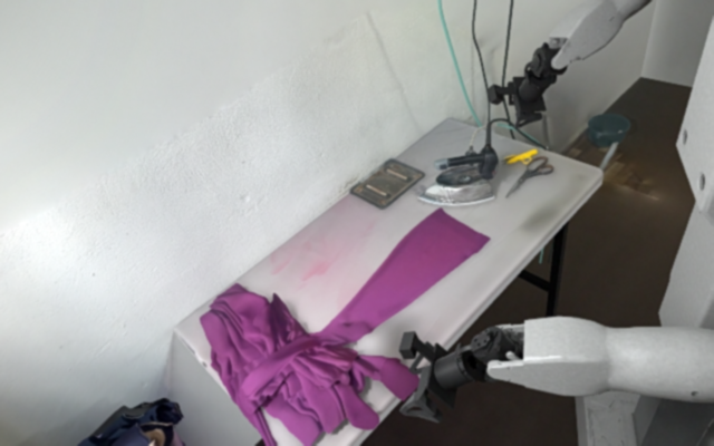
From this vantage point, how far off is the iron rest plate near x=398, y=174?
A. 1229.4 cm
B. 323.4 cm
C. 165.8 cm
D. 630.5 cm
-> C. 165.8 cm
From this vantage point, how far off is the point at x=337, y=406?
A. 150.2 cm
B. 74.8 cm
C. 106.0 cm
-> C. 106.0 cm
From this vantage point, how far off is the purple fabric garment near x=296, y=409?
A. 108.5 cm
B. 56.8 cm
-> A. 108.5 cm
